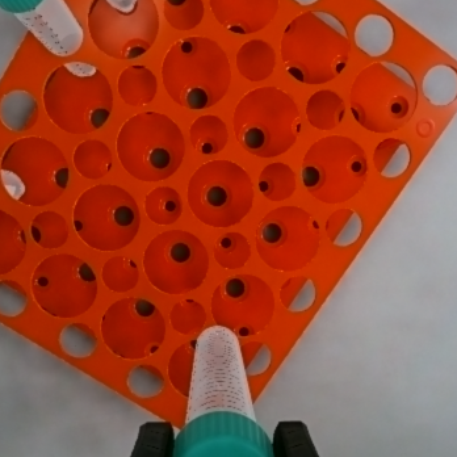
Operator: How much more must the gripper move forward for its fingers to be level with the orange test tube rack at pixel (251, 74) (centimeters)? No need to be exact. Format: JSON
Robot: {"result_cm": 20}
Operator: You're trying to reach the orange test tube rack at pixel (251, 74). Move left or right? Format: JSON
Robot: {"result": "right"}
